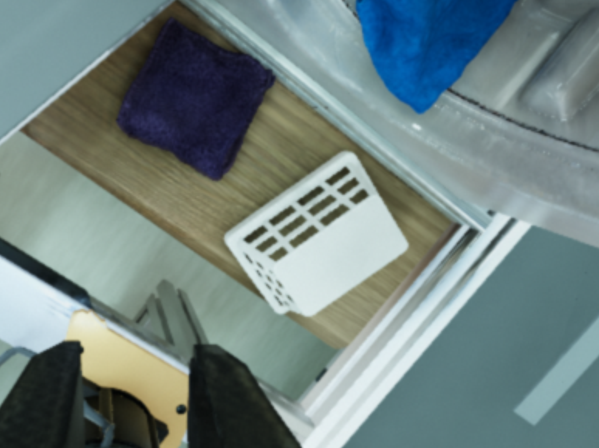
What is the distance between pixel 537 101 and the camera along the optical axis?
1.242ft

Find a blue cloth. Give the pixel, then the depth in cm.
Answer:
(418, 3), 34.0 cm

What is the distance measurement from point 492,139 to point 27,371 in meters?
0.373

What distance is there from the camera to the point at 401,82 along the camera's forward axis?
369mm

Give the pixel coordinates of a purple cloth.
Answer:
(208, 125)

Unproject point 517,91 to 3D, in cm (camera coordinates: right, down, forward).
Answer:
(12.8, -9.2, 39.3)

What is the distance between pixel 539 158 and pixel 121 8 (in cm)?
34.3

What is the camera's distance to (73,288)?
347 mm

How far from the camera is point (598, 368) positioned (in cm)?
93.5

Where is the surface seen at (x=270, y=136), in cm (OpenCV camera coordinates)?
(-4.0, -8.3, 47.3)

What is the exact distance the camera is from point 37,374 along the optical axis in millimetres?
85

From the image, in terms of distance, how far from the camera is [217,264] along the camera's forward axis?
1.608 ft

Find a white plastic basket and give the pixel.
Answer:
[356, 234]

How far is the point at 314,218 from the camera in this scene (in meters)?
0.462

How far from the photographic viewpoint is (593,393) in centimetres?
94.8
